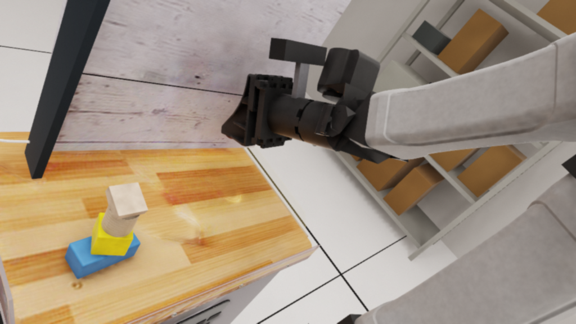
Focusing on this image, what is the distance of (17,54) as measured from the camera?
5.370 feet

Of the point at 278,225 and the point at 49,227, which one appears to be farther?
the point at 278,225

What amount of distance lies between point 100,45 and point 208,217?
0.261 meters

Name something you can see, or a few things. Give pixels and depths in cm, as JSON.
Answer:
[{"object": "blue rectangular block", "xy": [92, 264], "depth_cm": 36.1}, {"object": "beige block", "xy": [131, 197], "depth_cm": 34.7}, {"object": "beige wooden cylinder", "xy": [127, 226], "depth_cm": 35.1}, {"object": "yellow cube block", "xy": [114, 248], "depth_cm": 36.6}]

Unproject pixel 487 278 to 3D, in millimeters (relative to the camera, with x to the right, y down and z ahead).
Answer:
(128, 74, 229)

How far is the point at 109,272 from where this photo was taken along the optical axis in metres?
0.387

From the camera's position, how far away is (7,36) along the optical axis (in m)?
1.689

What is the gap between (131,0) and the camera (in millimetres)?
373

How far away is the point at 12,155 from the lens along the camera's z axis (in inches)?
16.70

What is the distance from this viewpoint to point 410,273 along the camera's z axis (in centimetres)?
208.3

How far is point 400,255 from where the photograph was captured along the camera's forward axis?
7.098ft

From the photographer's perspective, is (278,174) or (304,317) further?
(278,174)

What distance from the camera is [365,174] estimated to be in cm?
241.3

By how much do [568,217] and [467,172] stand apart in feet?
6.655

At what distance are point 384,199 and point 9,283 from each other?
85.81 inches

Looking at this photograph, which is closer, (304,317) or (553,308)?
(553,308)

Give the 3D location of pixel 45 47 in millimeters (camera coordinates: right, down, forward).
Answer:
(-1206, -569, 1779)

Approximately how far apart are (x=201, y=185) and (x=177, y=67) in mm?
186
